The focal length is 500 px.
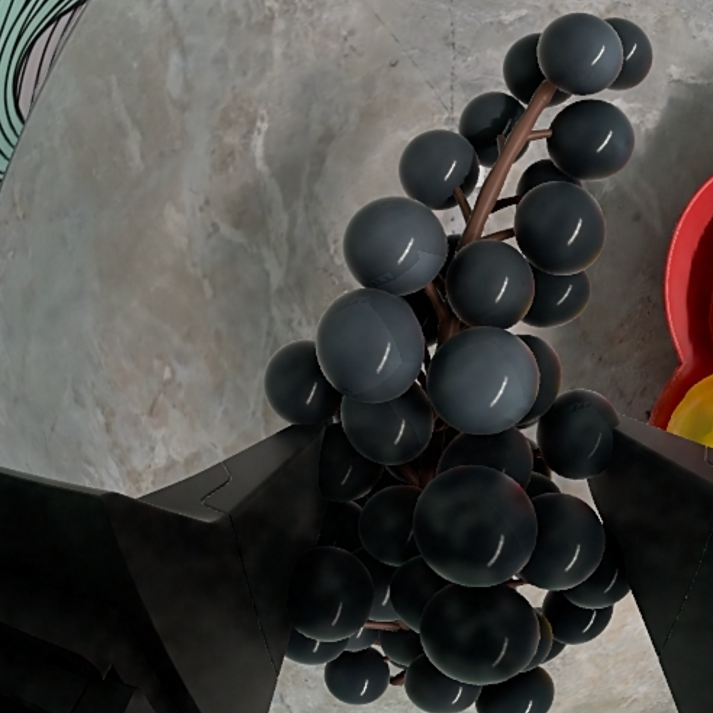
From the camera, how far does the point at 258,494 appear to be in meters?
0.069

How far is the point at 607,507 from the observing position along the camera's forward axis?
0.286 feet

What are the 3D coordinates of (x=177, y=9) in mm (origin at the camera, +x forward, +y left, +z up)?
(238, 117, 205)

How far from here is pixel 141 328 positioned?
264 millimetres

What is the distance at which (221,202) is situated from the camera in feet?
0.793

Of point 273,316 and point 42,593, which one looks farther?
point 273,316

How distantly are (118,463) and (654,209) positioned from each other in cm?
32.4

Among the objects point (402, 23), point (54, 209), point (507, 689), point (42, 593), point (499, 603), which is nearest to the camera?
point (42, 593)

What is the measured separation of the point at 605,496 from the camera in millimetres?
88

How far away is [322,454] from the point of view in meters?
0.096

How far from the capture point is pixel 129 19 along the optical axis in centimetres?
24.9

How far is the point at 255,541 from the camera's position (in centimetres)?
6.8

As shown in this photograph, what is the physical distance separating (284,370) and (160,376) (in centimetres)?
19.4

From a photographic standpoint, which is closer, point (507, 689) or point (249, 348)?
point (507, 689)

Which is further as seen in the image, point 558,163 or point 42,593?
point 558,163

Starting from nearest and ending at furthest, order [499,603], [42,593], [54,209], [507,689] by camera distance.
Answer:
[42,593] → [499,603] → [507,689] → [54,209]

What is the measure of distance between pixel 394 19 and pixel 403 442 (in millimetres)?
219

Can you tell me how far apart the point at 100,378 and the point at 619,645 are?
0.332 meters

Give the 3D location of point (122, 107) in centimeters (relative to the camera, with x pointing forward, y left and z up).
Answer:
(25.5, 14.8, 14.5)

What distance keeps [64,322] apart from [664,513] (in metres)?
0.323

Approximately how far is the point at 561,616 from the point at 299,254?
190 mm

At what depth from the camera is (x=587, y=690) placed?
22.2 centimetres

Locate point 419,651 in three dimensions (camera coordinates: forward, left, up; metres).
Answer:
(0.099, -0.012, -0.067)
